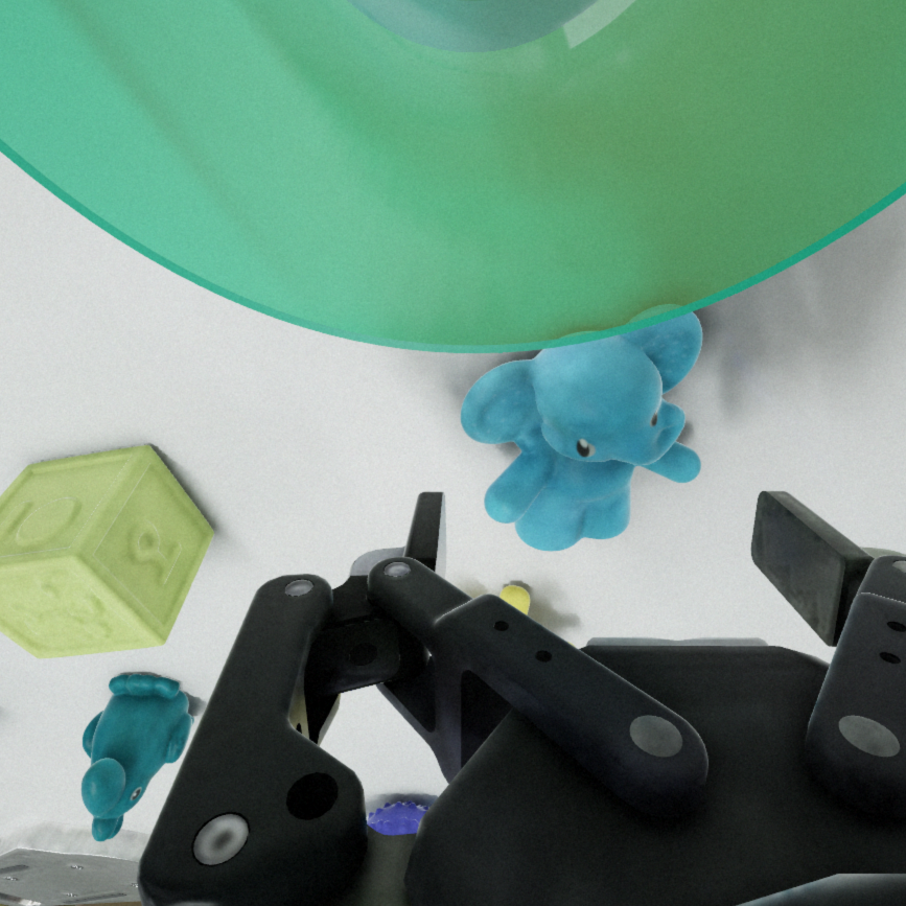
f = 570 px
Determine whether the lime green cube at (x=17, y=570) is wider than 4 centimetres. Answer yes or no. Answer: Yes.
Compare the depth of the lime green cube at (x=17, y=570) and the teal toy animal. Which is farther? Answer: The teal toy animal.
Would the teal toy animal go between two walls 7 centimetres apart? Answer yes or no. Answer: Yes.
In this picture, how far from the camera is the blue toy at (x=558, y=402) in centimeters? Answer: About 16.3 centimetres.
